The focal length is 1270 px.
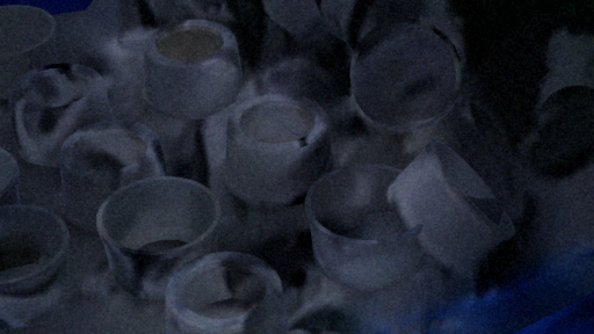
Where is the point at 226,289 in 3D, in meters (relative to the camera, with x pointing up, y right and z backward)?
(-0.051, -0.029, -0.531)

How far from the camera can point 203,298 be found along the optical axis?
53.1 cm

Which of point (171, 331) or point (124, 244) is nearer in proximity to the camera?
point (171, 331)

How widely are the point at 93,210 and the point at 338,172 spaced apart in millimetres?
114

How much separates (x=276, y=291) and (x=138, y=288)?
0.069 meters

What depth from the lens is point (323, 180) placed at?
53.5 centimetres

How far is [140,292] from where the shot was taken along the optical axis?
0.535 metres

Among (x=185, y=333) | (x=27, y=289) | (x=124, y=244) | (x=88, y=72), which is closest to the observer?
(x=185, y=333)

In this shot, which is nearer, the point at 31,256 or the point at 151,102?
the point at 31,256

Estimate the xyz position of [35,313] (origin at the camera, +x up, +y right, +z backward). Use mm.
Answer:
(-62, -111, -538)

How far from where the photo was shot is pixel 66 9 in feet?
2.352

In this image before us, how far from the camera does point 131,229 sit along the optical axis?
56.3 centimetres

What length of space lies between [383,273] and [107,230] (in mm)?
121

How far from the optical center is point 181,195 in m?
0.559

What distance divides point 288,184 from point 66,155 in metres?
0.102

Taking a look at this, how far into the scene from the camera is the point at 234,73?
24.68 inches

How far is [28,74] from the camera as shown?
62.8 centimetres
